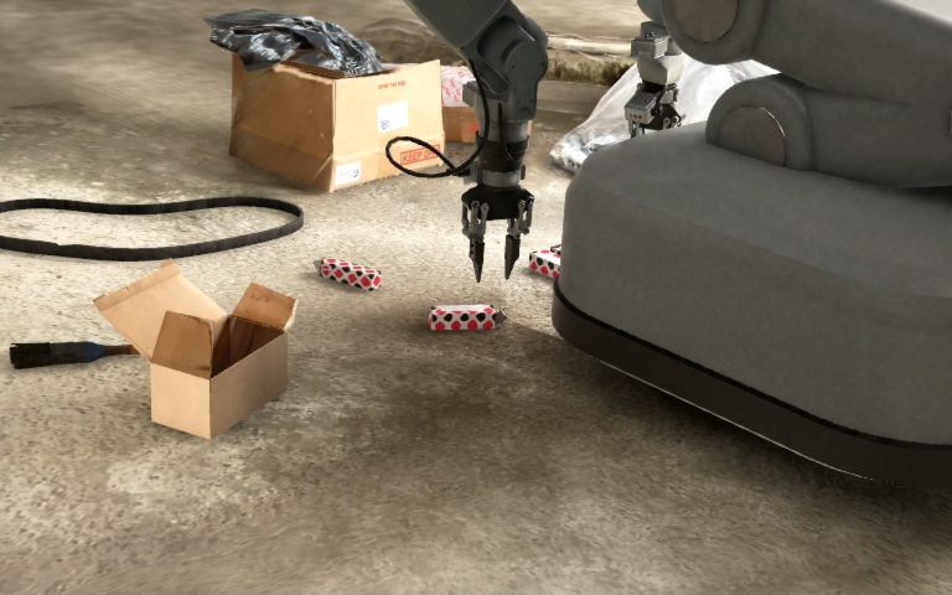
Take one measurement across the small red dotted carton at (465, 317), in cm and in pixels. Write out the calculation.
True size ≈ 10.1 cm
Opposite edges: (428, 317), (506, 317)
Apparent size = 506 - 428 = 78 px
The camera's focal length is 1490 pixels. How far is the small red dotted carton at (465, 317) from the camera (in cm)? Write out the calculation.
Depth = focal length * true size / apparent size = 1490 * 10.1 / 78 = 192.9 cm
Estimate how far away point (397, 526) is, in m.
1.449
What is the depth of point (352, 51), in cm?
246.5
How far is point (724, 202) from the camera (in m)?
1.567
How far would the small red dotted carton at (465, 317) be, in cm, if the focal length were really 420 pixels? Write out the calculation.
Depth = focal length * true size / apparent size = 420 * 10.1 / 78 = 54.4 cm
